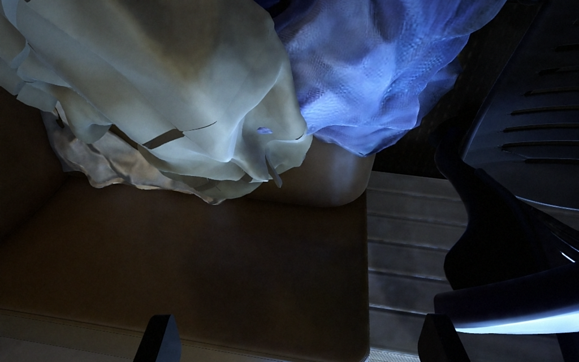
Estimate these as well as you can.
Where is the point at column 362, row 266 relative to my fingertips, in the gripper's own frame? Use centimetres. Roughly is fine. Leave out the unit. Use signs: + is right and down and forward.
[10, 25, 28]

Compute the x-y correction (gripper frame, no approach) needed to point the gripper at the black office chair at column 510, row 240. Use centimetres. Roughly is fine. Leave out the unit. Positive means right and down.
[18, 8]

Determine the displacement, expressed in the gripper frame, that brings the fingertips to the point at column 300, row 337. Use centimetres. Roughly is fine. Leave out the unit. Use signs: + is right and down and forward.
[1, 27, 17]

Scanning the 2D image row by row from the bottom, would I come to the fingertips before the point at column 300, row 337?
no

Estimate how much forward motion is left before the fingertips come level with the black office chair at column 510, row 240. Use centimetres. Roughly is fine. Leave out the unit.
13

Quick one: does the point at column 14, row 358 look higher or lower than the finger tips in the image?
lower

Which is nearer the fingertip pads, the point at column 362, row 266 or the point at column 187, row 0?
point at column 187, row 0

